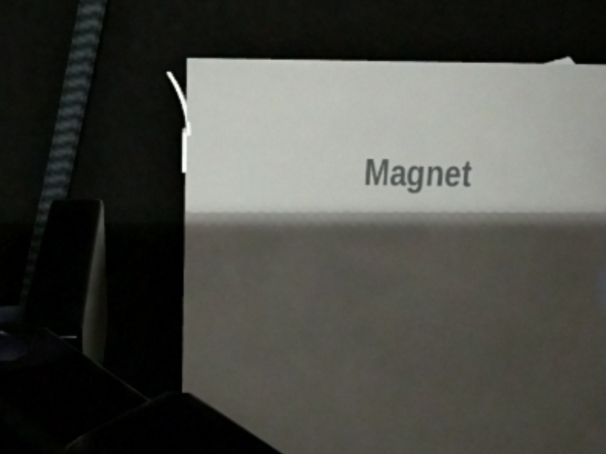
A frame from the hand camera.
**If the end effector wanted to touch pixel [524, 233], how should it shift along each of its own axes in m? Round it.**
right: 0.03 meters / down: 0.01 meters / forward: 0.02 meters

**What's the spacing between the jaw tips and the braided cable in m? Round it.**
approximately 0.06 meters

**How much lateral travel brings the tool tip in line with pixel [159, 389] in m? Round it.**
left: 0.04 meters

**What's the approach-axis offset to pixel [159, 389] from the fingertips in m? Round it.**
approximately 0.04 meters

